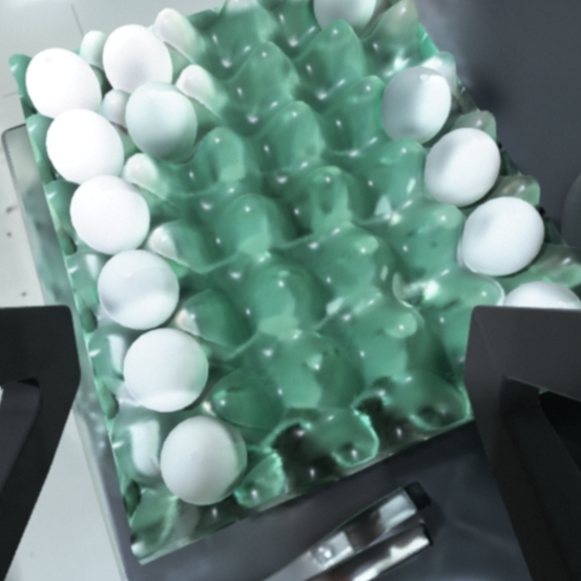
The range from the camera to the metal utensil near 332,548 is 31.6 centimetres.
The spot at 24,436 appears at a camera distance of 7.3 centimetres.
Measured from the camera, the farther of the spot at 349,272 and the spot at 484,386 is the spot at 349,272.
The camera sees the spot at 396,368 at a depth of 29.3 centimetres.
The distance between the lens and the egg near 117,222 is 28.8 centimetres.
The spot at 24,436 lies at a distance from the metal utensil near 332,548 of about 28.3 centimetres.
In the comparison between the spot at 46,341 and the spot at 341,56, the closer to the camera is the spot at 46,341.
